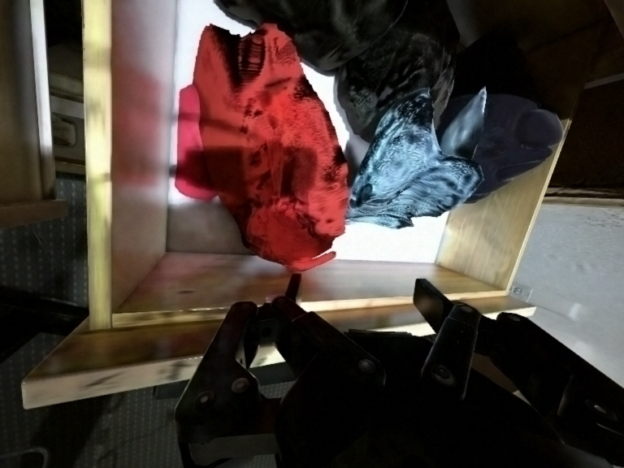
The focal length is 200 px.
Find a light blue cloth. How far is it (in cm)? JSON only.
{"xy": [412, 189], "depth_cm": 28.9}
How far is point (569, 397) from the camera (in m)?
0.06
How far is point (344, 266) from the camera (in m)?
0.35
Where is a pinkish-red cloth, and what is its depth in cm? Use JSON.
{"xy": [193, 167], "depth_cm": 25.3}
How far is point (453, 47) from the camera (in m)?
0.26
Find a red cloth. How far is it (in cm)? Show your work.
Location: (259, 127)
Edges: (207, 164), (331, 120)
Size in the image = √((331 - 207)² + (164 - 120)²) = 132 px
True size ≈ 15.8 cm
Distance from the camera = focal length · true size / size in the image = 200 · 15.8 / 132 = 23.9 cm
